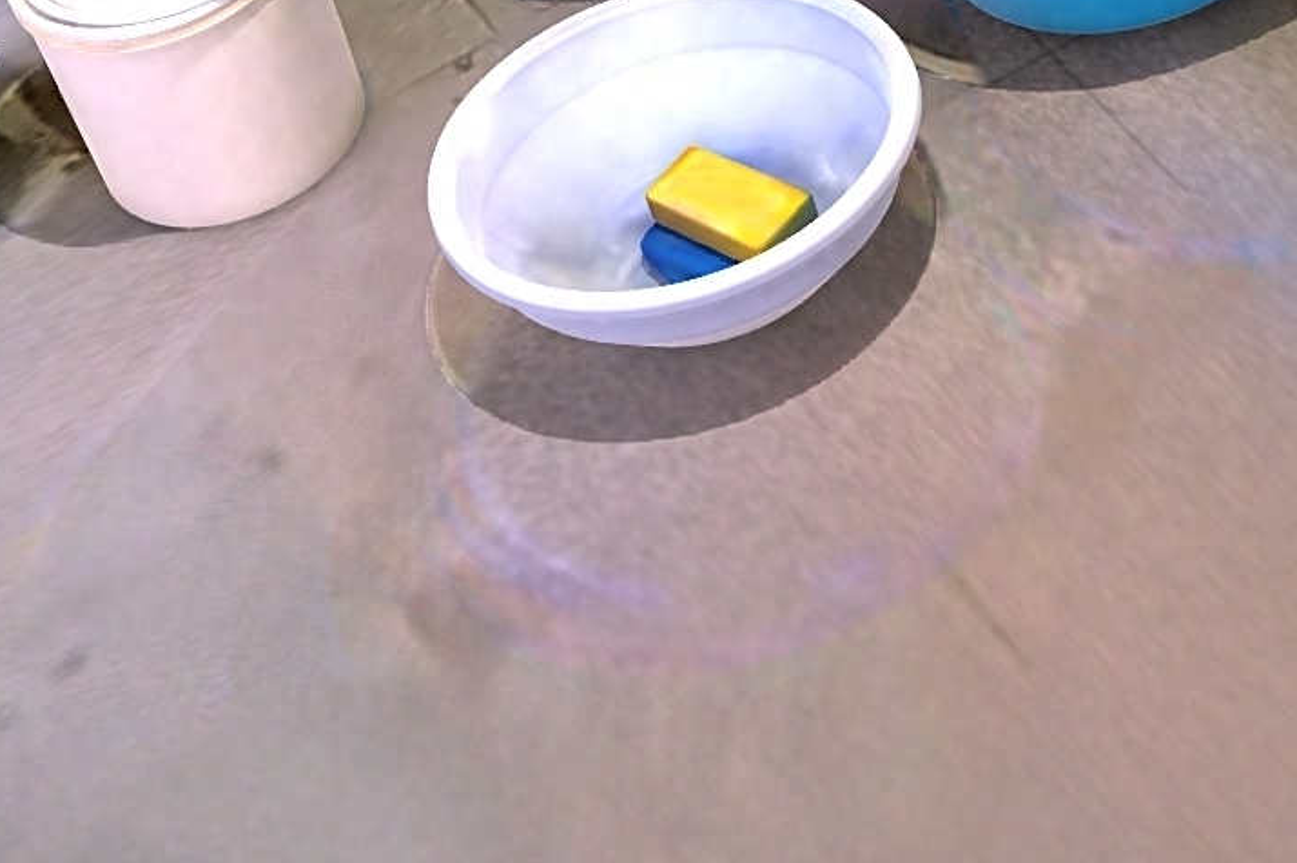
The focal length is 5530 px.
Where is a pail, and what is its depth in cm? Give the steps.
Position in the image: (213, 136)
Endpoints: (61, 94), (333, 1)
Size in pixels = sqrt((333 - 61)**2 + (94 - 1)**2) = 287 px
Actual size ~ 20.5 cm
Distance = focal length * actual size / size in pixels = 5530 * 20.5 / 287 = 395.0 cm
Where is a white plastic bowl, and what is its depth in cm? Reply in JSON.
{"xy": [519, 178], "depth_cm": 383.8}
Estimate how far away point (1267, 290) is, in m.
3.606
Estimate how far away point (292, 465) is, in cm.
375.7
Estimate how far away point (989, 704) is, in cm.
340.3
